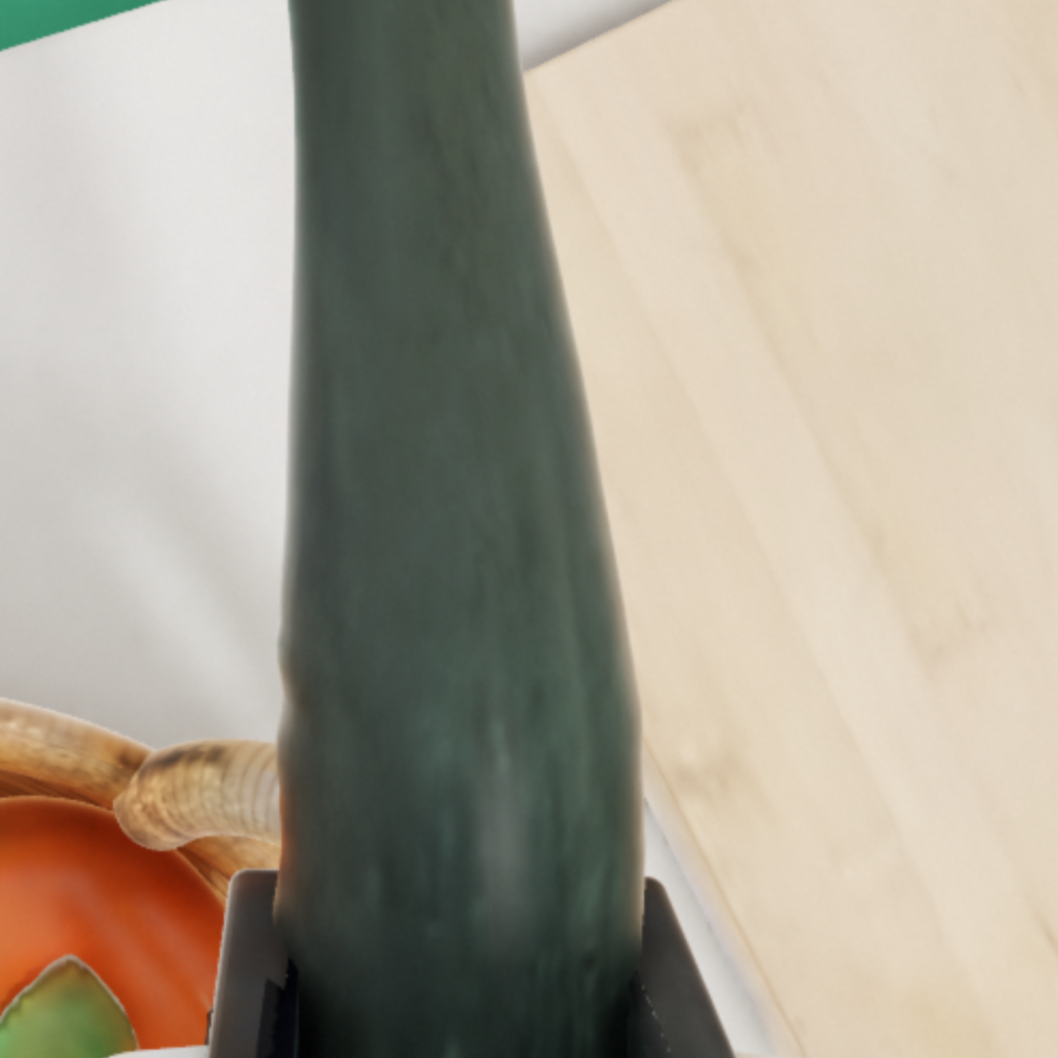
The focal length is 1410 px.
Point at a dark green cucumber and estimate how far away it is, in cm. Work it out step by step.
Position in the image: (412, 402)
Edges: (281, 552), (613, 550)
Size in the image = √((613 - 281)² + (552 - 550)²) = 332 px
Real size ≈ 3.0 cm
Depth = focal length × real size / size in the image = 1410 × 3.0 / 332 = 12.7 cm
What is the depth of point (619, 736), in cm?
12.5
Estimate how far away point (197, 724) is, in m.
0.31
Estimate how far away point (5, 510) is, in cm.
30.3
